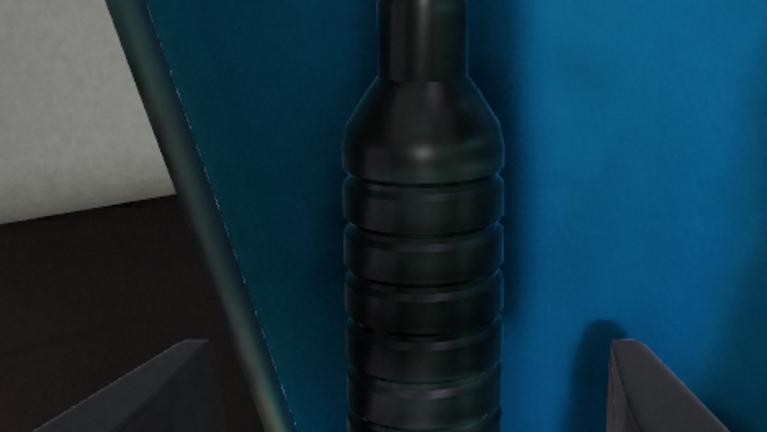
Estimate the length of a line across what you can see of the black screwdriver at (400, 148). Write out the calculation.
Actual span ≈ 1.5 cm
Opposite edges: (342, 148), (503, 148)
Span in the image = 503 - 342 = 161 px
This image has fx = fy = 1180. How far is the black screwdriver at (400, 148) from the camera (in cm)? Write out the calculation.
Depth = focal length · actual span / span in the image = 1180 · 1.5 / 161 = 11.0 cm
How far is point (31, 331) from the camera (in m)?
0.88
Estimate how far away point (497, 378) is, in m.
0.11
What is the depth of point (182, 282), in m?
0.87
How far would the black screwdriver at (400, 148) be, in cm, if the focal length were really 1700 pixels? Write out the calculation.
Depth = focal length · actual span / span in the image = 1700 · 1.5 / 161 = 15.8 cm
